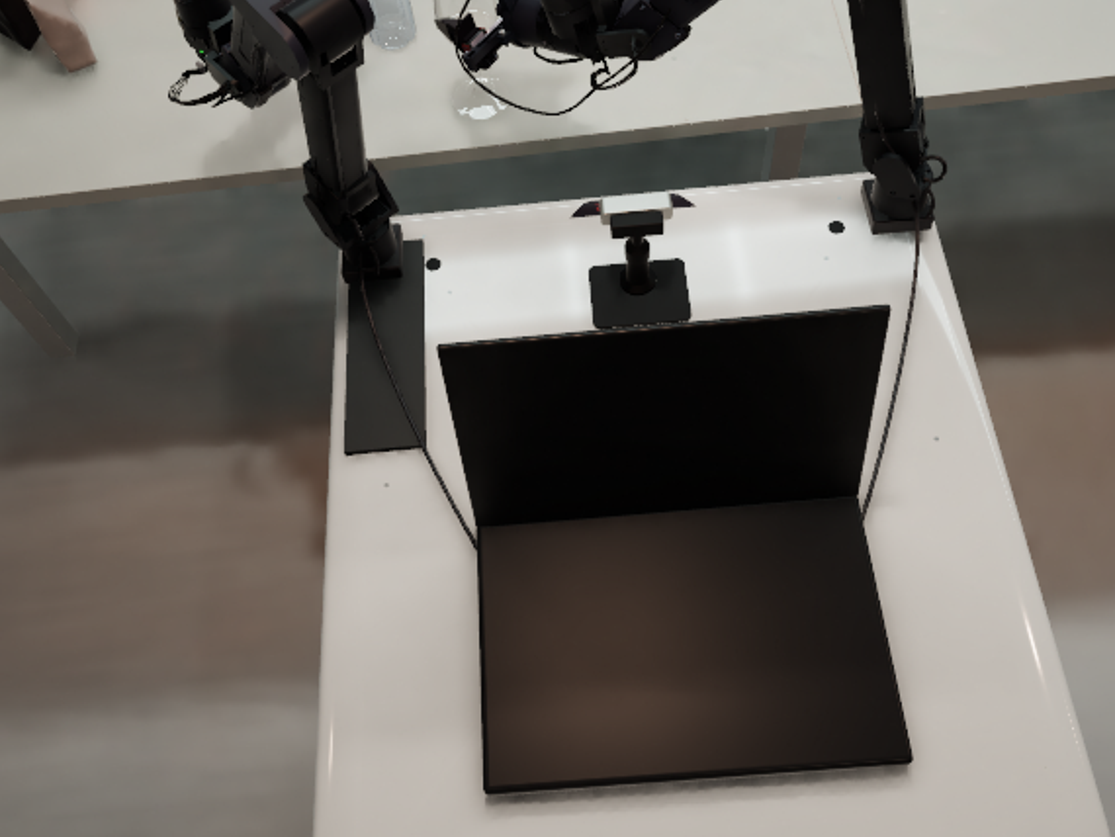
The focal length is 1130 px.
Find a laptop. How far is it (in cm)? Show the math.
Location: (742, 599)
Edges: (663, 324), (701, 779)
Span in pixels = sqrt((701 - 663)^2 + (779 - 324)^2) = 457 px
Physical span: about 40.4 cm
Depth = focal length * physical span / span in pixels = 1130 * 40.4 / 457 = 99.9 cm
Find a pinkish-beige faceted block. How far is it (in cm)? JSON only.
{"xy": [77, 53], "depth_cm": 149.5}
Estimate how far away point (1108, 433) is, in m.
1.963
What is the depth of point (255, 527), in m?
1.990
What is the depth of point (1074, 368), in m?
2.030
